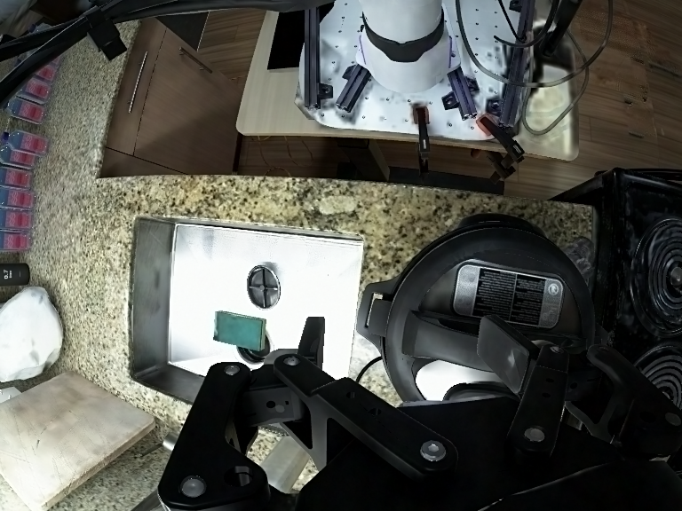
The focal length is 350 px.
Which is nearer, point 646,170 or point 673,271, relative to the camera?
point 673,271

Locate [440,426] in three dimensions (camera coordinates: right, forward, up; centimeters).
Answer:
(2.6, 8.0, -4.4)

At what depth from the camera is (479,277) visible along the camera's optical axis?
0.980 feet

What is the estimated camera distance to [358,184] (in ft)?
1.84

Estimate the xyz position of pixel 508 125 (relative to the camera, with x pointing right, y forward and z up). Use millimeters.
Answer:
(287, 516, 223)

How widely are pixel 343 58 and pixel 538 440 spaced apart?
2.307ft

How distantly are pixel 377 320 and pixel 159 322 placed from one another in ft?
2.22

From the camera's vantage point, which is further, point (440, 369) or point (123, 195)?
point (123, 195)

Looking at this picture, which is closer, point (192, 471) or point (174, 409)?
point (192, 471)

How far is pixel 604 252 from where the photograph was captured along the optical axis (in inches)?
16.98

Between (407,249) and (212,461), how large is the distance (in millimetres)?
499

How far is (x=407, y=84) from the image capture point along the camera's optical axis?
1.695 feet

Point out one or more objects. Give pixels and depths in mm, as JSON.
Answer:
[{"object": "cabinet door", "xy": [178, 131], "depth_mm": 1046}, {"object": "sink stopper", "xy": [261, 277], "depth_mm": 753}, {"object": "bottle", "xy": [10, 278], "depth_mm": 719}, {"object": "wooden cutting board", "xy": [57, 444], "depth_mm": 463}]

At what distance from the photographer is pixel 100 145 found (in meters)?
0.71

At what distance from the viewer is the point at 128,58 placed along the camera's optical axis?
0.72 m

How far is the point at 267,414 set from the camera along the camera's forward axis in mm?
103

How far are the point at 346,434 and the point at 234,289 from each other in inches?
29.03

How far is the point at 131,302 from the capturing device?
27.29 inches
